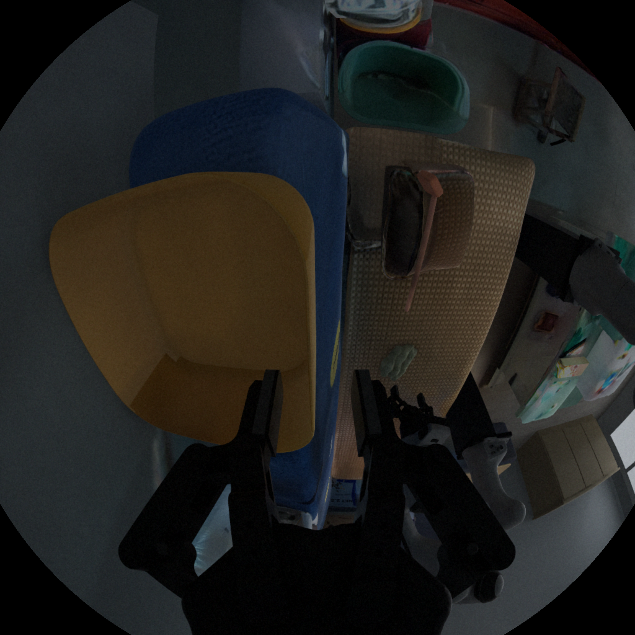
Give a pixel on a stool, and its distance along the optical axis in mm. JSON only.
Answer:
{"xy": [517, 113], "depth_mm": 524}

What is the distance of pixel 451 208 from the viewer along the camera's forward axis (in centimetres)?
40.6

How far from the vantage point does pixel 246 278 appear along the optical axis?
0.190 meters

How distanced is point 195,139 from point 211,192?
0.047 metres

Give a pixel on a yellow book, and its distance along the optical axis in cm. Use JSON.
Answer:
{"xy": [570, 364], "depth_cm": 62.9}

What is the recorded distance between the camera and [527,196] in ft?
1.444

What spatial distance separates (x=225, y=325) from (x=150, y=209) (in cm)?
12.1

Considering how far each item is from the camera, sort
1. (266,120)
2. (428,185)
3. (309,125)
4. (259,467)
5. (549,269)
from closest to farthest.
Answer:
(259,467) < (266,120) < (309,125) < (428,185) < (549,269)

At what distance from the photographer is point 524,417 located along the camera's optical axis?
0.849m

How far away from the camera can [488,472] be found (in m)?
0.673

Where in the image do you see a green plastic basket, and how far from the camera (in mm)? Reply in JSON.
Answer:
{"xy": [438, 89], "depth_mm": 534}

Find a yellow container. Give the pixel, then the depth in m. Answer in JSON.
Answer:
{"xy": [193, 264], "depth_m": 0.186}

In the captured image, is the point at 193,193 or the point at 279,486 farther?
the point at 279,486

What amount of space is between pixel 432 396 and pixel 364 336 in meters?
0.411

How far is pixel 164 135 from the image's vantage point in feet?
0.453

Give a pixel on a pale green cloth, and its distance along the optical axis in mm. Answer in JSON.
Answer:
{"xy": [395, 364], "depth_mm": 755}

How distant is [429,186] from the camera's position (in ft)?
1.128

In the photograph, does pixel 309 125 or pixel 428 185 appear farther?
pixel 428 185

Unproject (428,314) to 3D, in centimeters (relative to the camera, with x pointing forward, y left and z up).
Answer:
(67.0, -31.2, 1.0)

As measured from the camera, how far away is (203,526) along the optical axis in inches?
8.97

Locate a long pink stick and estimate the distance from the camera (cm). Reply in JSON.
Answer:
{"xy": [431, 179], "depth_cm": 32.5}

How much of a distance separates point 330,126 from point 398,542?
0.345m

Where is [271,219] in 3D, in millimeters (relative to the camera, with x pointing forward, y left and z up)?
(163, 32, 67)
